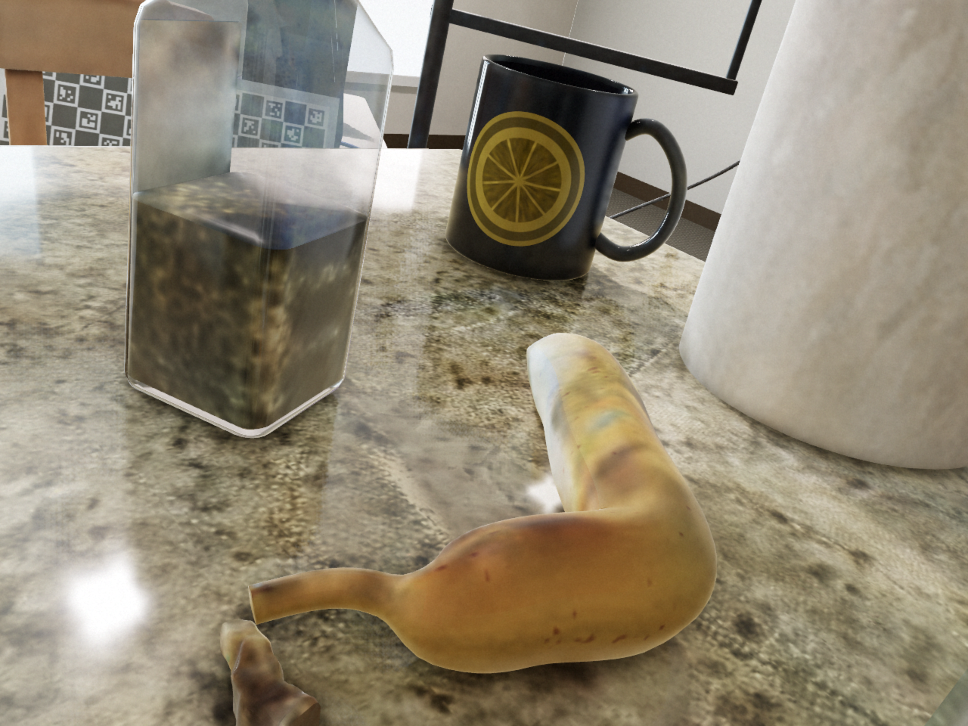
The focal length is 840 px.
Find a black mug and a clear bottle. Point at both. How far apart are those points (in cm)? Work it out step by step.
Black mug: at (517, 174), depth: about 41.7 cm
Clear bottle: at (224, 181), depth: about 22.4 cm
Difference in the image plane: about 9.7 cm
Depth difference = 41.7 - 22.4 = 19.3 cm
Total distance = sqrt(difference in the image plane^2 + depth difference^2) = sqrt(9.7^2 + 19.3^2) = 21.6 cm
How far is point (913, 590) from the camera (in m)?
0.263
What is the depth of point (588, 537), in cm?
19.2
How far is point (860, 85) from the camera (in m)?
0.293
